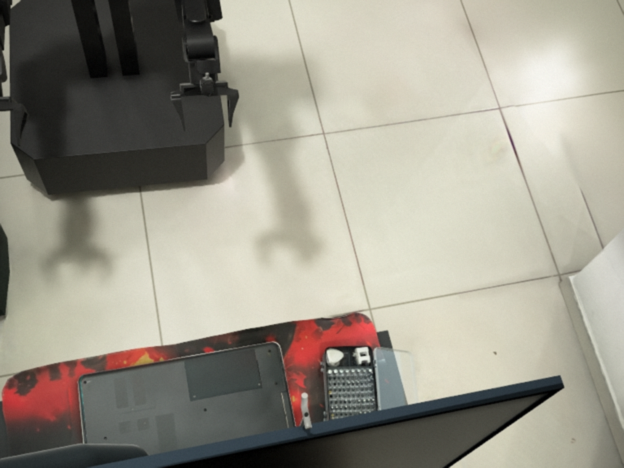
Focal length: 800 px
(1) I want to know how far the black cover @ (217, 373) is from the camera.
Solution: 1.50 m
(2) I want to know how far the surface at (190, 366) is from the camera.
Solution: 1.50 m
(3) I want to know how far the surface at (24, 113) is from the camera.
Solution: 1.74 m
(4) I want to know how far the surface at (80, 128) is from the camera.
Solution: 2.31 m
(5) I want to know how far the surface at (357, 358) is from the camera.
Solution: 1.52 m
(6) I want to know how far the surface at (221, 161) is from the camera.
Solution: 2.53 m
